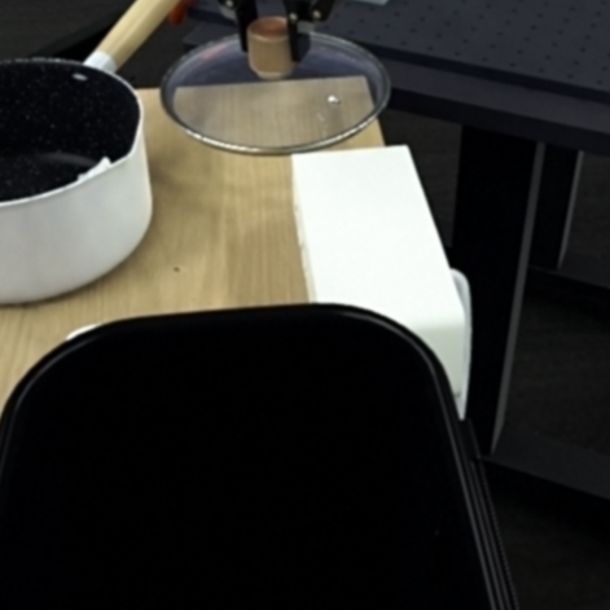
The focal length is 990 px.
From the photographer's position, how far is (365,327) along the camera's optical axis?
11.88 inches

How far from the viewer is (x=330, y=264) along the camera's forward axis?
0.549 meters

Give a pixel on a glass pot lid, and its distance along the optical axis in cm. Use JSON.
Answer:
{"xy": [263, 118], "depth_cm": 67.4}

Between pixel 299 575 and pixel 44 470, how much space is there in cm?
12.7

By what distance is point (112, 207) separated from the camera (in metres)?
0.600

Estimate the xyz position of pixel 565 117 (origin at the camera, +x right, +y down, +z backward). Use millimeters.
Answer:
(207, -149, -765)

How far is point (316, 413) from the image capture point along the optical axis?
0.330 meters

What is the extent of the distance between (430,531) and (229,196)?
0.431 meters

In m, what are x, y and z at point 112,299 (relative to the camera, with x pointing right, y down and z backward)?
(-0.118, -0.004, -0.616)

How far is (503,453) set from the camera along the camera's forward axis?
4.375ft

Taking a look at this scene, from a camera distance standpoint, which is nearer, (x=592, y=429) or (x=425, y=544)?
(x=425, y=544)

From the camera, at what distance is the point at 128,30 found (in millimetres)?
701

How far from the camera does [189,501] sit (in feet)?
1.160

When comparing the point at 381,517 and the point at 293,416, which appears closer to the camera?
the point at 293,416

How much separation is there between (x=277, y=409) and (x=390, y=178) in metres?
0.306

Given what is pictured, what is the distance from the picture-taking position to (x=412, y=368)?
0.964 ft

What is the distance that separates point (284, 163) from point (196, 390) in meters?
0.417

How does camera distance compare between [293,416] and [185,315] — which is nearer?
[185,315]
